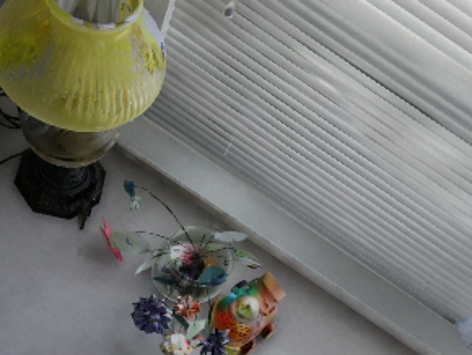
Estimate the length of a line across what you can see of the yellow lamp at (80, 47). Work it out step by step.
True size: about 18.9 cm
Endpoints: (1, 87), (149, 13)
Size in the image = sqrt((149 - 1)^2 + (87 - 13)^2) = 165 px
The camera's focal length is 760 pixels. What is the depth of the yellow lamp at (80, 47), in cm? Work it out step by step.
Distance = focal length * true size / size in the image = 760 * 18.9 / 165 = 87.1 cm
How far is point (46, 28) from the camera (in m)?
0.806
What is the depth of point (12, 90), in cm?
83.1
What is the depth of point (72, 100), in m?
0.823
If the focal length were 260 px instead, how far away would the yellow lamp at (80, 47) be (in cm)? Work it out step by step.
Distance = focal length * true size / size in the image = 260 * 18.9 / 165 = 29.8 cm
